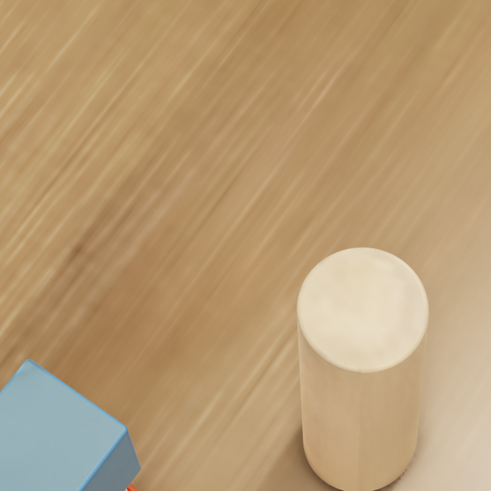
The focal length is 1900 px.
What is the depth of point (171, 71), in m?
0.549
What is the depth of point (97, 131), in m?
0.542
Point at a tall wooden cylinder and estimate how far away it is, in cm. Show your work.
Pixel: (349, 423)
Endpoints: (299, 369), (423, 369)
Size in the image = 423 - 299 = 124 px
Real size ~ 2.9 cm
Distance from the camera = focal length * real size / size in the image = 1900 * 2.9 / 124 = 44.4 cm
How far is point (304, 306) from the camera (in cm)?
42.0
